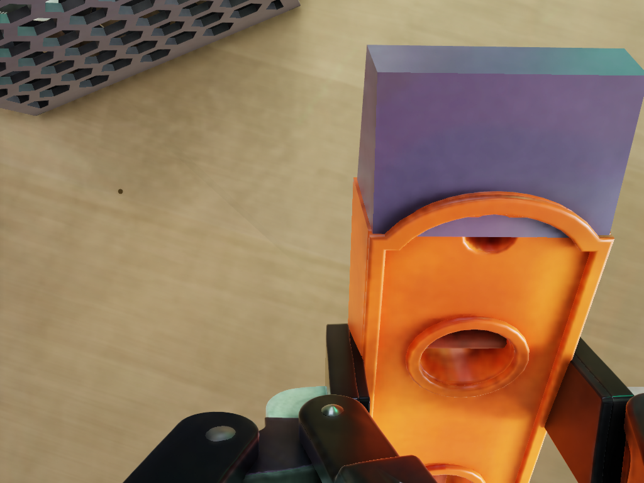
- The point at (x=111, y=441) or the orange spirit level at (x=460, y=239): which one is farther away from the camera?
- The point at (x=111, y=441)
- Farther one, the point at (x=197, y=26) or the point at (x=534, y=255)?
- The point at (x=197, y=26)
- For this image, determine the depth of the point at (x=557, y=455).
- Around 33.4 centimetres
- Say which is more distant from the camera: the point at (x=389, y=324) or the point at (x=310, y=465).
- The point at (x=389, y=324)
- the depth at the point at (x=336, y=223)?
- Around 33.8 centimetres
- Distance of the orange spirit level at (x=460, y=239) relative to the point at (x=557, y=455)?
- Around 24.2 centimetres
